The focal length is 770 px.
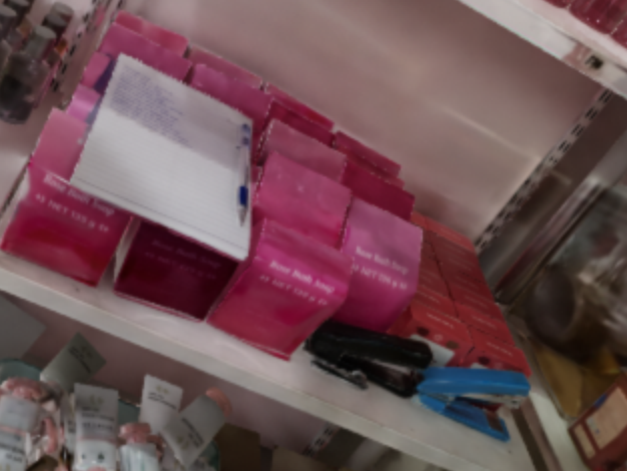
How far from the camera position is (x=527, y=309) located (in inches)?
41.94

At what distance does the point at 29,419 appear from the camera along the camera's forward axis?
2.639 feet

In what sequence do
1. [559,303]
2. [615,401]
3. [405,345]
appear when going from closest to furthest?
[405,345] → [615,401] → [559,303]

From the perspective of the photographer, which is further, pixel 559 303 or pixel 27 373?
pixel 559 303

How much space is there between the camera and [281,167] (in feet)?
2.42

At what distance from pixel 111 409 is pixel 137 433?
0.04 m

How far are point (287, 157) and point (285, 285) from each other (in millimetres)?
166

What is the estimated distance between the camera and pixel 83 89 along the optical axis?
672 millimetres

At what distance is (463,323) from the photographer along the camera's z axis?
2.680 feet

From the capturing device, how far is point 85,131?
633 millimetres

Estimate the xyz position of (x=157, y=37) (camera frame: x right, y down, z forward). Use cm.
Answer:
(-17.4, -22.1, 83.4)

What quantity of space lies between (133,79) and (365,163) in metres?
0.28

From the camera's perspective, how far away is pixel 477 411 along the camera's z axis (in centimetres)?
82.3

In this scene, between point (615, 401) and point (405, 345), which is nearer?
point (405, 345)

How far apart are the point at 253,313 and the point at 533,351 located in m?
0.49

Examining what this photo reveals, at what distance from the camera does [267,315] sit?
2.255 feet

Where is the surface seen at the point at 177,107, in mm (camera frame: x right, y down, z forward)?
(-134, -126, 740)
